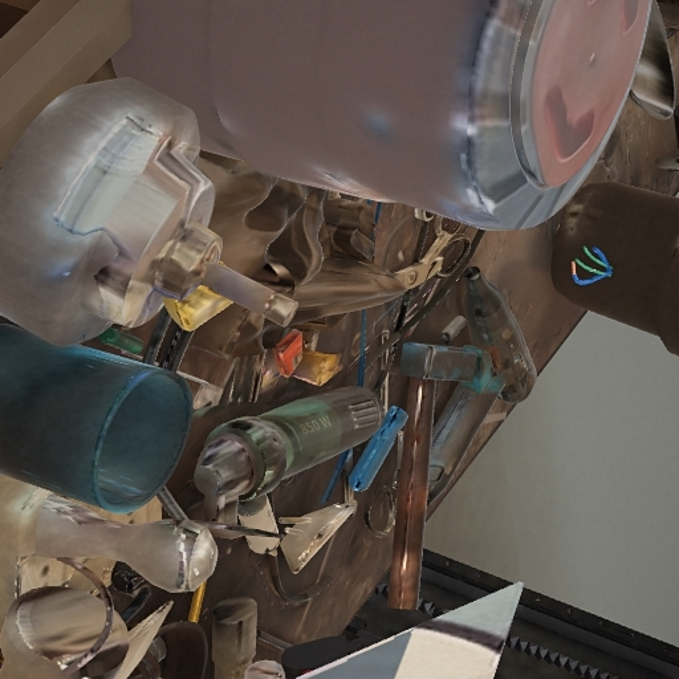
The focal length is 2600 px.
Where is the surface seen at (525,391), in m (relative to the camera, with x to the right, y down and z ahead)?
(0.181, 0.051, 2.522)

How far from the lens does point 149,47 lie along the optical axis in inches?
71.27

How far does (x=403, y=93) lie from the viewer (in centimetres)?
169.8

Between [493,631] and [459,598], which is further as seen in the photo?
[459,598]

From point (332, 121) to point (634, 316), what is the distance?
88.6cm

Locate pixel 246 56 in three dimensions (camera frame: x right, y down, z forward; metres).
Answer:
(-0.063, -0.191, 1.753)

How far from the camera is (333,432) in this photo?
7.213 feet

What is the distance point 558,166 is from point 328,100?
178 millimetres

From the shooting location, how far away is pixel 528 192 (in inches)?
69.98

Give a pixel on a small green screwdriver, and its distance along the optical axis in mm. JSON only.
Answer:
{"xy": [113, 340], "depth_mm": 1949}

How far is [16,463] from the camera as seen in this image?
5.856ft

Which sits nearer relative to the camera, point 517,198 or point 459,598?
point 517,198

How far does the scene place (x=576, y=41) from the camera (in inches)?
69.29

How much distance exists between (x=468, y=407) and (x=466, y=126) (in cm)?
81.1

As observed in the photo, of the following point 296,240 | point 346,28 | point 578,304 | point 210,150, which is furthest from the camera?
point 578,304

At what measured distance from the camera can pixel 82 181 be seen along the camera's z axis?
1706 mm

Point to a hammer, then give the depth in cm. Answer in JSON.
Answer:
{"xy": [409, 548], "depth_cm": 238.8}

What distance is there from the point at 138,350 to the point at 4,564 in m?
0.21

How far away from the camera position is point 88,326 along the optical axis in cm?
179.7

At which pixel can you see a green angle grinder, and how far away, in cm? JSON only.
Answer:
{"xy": [348, 417], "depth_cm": 222.5}
